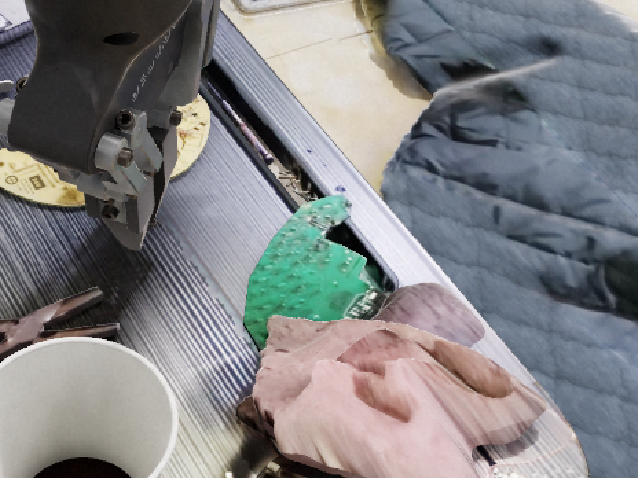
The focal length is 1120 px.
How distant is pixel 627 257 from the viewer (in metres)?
0.915

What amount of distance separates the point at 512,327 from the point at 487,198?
131 millimetres

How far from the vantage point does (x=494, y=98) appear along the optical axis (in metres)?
1.047

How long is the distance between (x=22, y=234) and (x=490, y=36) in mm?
661

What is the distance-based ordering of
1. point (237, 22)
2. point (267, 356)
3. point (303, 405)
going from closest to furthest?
point (303, 405) → point (267, 356) → point (237, 22)

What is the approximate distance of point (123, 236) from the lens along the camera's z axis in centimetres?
41.1

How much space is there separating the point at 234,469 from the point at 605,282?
0.494m

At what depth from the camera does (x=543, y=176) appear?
0.984 metres

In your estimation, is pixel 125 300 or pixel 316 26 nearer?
pixel 125 300

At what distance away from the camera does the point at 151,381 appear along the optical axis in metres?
0.441

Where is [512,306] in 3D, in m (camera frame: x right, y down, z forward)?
(0.155, 0.055, 0.901)

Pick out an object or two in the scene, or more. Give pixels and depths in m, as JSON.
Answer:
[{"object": "pink rag", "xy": [305, 397], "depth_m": 0.494}, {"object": "paper cup", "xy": [85, 405], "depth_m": 0.468}, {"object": "red-handled pliers", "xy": [32, 326], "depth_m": 0.537}]

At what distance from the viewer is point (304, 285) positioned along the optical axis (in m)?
0.581

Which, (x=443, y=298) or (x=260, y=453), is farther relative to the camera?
(x=443, y=298)

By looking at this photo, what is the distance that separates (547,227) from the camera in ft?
3.082

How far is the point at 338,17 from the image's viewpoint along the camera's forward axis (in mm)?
1166

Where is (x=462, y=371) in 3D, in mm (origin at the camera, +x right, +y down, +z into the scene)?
(69, 63, 534)

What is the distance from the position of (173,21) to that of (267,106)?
374 millimetres
